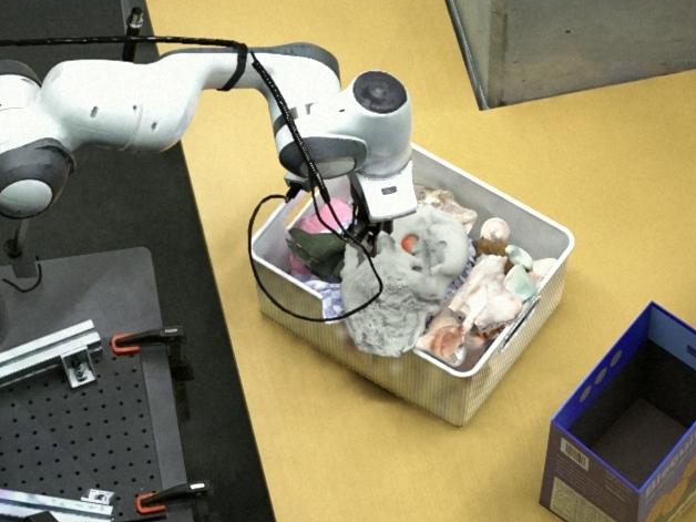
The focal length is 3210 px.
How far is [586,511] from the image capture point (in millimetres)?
4393

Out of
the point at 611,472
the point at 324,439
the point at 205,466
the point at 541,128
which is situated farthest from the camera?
the point at 205,466

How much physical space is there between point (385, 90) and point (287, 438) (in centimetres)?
68.0

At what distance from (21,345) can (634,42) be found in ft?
3.367

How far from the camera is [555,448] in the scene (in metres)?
4.330

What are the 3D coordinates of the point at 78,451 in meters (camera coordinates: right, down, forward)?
(-0.380, 0.268, 4.516)

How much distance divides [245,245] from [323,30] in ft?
1.354

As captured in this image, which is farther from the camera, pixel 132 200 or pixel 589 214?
pixel 132 200

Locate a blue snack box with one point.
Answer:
[610,494]

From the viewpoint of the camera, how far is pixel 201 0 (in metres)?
4.970

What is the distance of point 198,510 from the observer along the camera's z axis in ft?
14.772

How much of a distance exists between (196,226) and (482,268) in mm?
1292

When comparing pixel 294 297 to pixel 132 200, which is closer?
pixel 294 297

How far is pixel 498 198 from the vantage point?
4578mm

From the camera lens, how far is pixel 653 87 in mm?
4877

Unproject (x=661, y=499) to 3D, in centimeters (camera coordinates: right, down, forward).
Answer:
(42.3, 32.2, 433.8)

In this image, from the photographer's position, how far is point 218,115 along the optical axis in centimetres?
484.9

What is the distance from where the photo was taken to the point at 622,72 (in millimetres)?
4860
